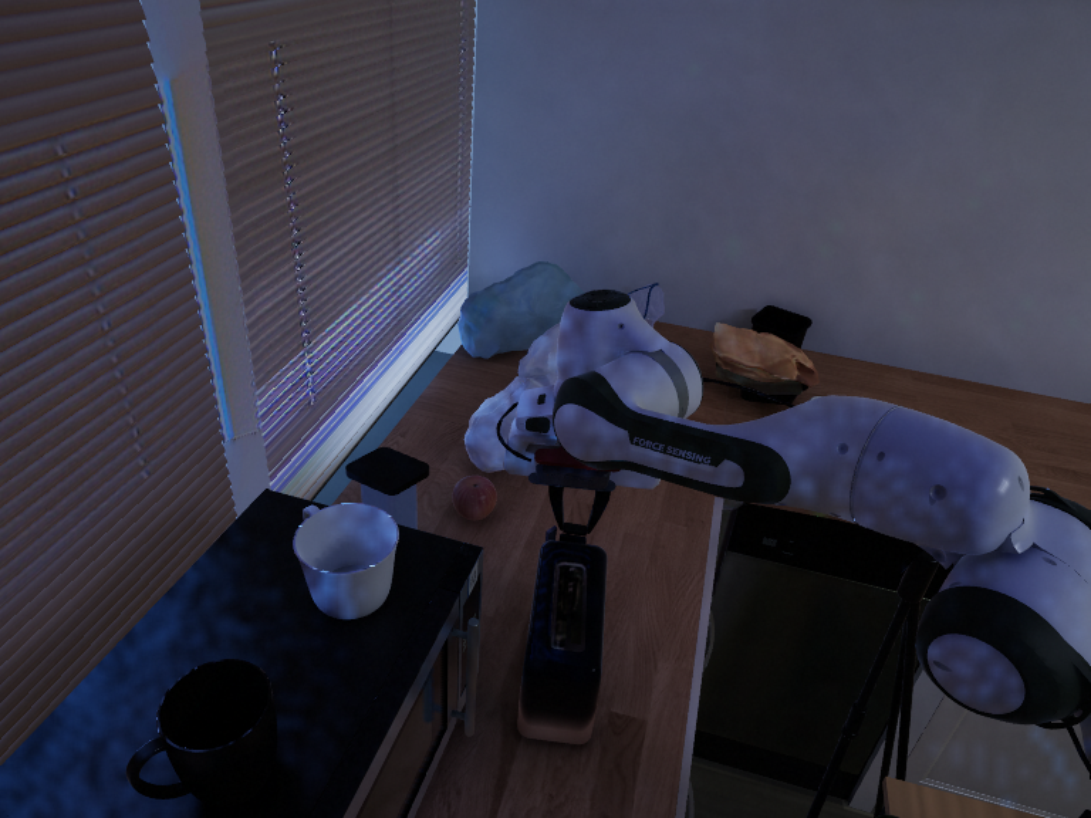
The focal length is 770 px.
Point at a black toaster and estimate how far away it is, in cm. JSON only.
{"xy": [567, 715], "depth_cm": 94.6}
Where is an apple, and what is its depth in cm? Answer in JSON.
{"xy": [472, 493], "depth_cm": 128.7}
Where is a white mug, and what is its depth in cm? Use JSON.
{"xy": [338, 557], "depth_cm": 86.1}
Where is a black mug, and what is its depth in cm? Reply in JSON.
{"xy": [201, 719], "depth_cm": 66.0}
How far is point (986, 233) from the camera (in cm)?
169.6
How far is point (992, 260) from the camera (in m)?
1.722
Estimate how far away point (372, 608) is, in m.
0.812
